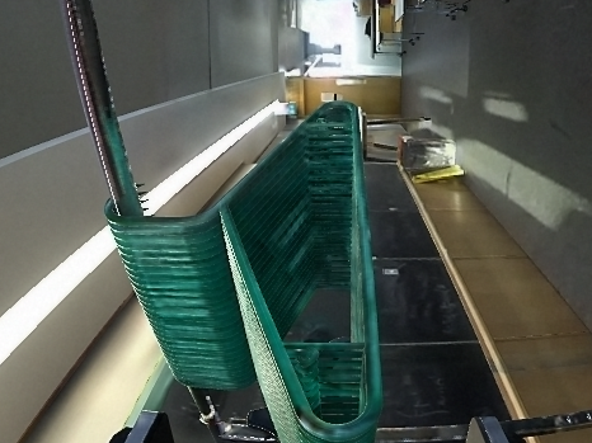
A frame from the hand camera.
camera depth of the surface at [304, 192] = 535mm
z offset the surface at [380, 433] from the silver clothes rail near [83, 51] = 342mm
range to the green hanger near [296, 390] = 235mm
farther object (the surface at [328, 220] | the surface at [139, 290]) = the surface at [328, 220]
